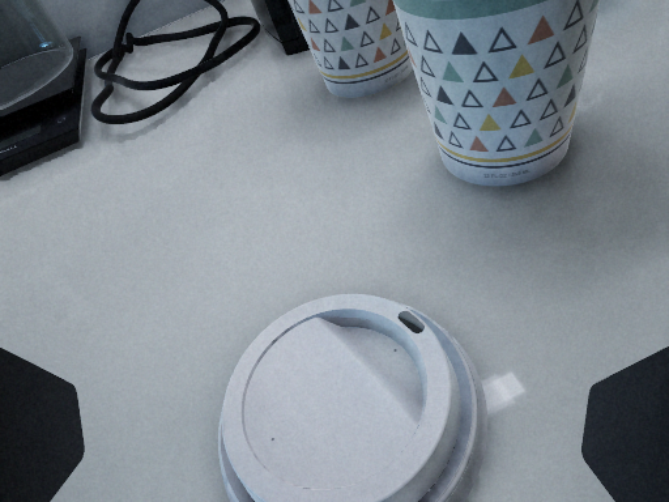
If you measured straight from the black kitchen scale @ (x=24, y=139) to pixel (x=618, y=438) with a ruler, what would you get (meters)?

0.431 m

How far from the camera would you say the black kitchen scale @ (x=24, y=139) is (meters)?

0.379 m

Estimate the distance between the camera and pixel (x=618, y=438). [meters]

0.064 m

